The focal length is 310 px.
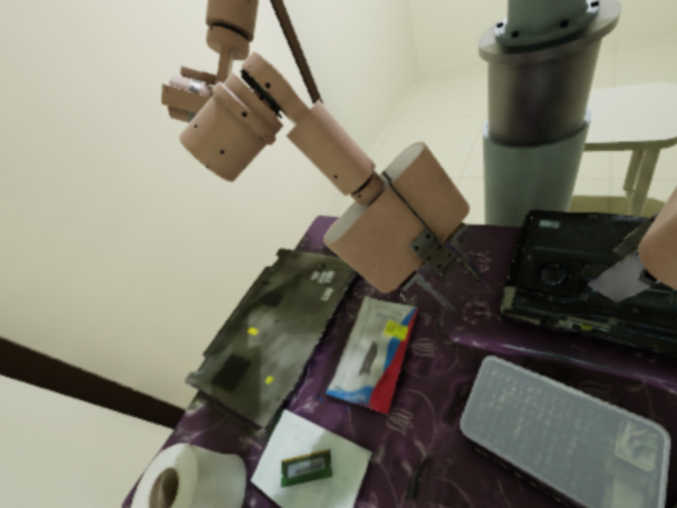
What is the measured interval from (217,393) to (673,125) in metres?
1.42

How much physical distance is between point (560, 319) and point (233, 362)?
507mm

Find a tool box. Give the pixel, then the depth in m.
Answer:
(573, 468), 0.268 m

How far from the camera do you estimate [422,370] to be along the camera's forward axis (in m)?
0.42

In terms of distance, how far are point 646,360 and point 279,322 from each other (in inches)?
20.12

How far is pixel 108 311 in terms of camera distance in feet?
3.44

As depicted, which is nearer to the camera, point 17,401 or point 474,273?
point 474,273

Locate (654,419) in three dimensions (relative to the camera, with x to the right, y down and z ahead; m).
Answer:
(0.327, 0.171, 0.305)

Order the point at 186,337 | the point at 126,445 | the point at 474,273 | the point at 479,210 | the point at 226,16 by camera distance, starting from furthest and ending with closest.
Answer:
the point at 479,210
the point at 186,337
the point at 126,445
the point at 226,16
the point at 474,273

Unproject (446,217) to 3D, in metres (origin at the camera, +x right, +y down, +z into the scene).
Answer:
(0.122, -0.040, 0.340)

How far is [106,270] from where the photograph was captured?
1.03m

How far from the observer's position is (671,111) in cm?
94.0

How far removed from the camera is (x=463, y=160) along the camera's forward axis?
1.85m

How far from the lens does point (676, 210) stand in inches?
6.55

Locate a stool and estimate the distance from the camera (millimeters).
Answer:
(626, 122), 978 millimeters

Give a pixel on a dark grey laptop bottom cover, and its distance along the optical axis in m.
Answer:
[291,307], 0.575 m

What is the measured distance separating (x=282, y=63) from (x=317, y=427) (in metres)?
1.61

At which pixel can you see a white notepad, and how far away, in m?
[322,501], 0.361 m

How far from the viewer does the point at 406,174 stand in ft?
1.03

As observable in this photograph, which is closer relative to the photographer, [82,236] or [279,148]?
[82,236]

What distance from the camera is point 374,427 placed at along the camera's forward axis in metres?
0.40
